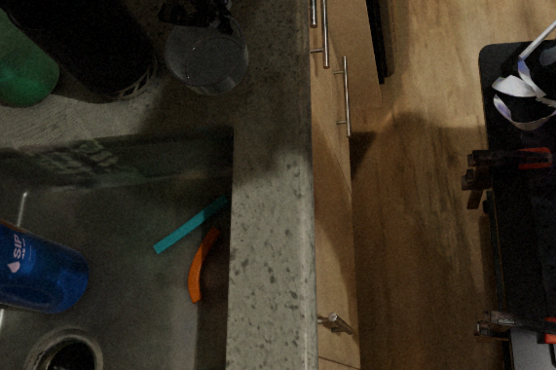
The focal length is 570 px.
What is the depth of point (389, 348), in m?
1.41
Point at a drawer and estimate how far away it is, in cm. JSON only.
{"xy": [343, 113], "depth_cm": 144.8}
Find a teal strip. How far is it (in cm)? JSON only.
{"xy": [211, 207], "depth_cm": 83.2}
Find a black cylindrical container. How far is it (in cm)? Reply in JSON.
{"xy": [105, 55], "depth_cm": 64.7}
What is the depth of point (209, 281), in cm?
79.5
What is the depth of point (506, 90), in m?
0.77
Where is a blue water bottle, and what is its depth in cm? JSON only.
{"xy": [22, 273], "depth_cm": 68.2}
